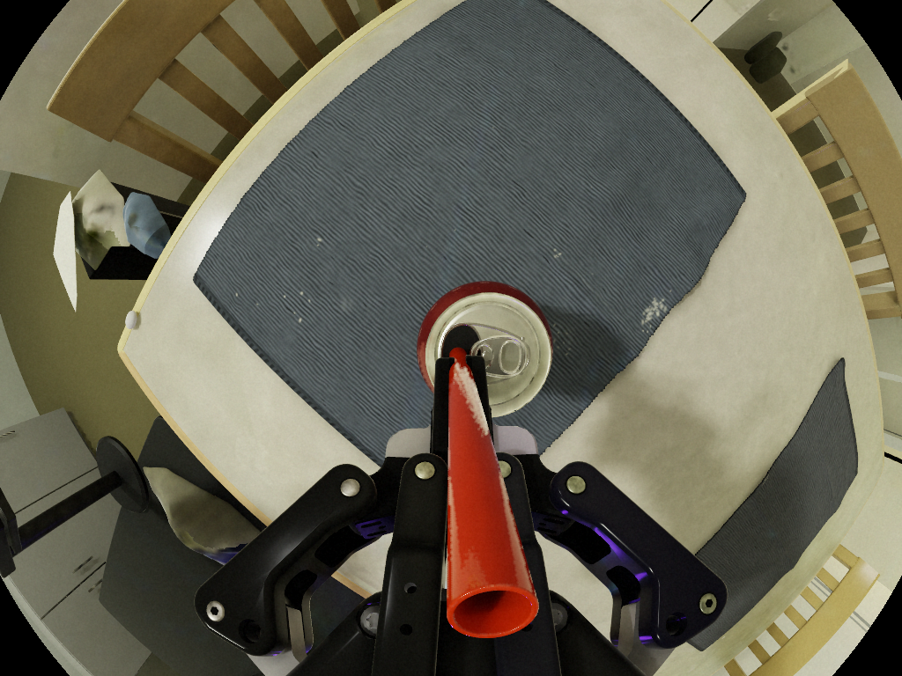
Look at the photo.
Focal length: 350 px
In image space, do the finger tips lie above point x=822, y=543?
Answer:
Yes.
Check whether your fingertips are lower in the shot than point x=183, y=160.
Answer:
Yes.
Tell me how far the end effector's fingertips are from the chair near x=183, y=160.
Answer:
The fingertips are 40.6cm from the chair near x=183, y=160.
